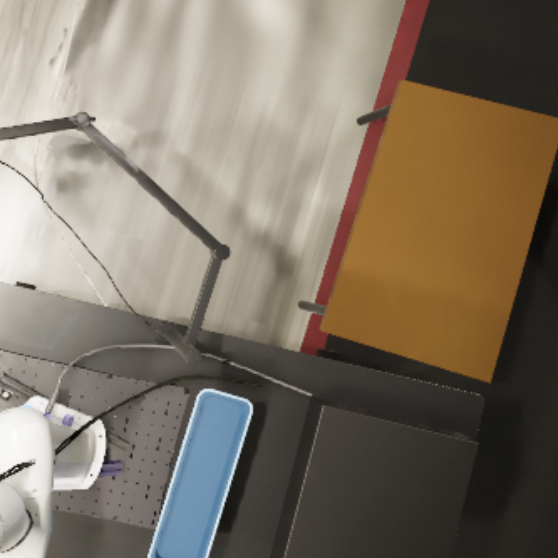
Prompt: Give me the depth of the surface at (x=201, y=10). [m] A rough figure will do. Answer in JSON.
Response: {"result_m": 2.5}

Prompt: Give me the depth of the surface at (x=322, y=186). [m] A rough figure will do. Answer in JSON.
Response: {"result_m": 2.6}

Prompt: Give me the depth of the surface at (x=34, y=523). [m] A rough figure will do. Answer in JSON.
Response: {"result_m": 1.2}

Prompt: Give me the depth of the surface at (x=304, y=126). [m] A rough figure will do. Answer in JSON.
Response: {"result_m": 2.6}

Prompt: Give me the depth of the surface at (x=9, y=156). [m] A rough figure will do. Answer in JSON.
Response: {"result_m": 2.4}

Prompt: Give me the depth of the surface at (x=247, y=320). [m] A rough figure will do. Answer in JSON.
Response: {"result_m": 2.6}

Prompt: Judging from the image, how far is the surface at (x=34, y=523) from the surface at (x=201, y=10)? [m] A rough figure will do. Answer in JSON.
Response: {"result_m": 1.7}

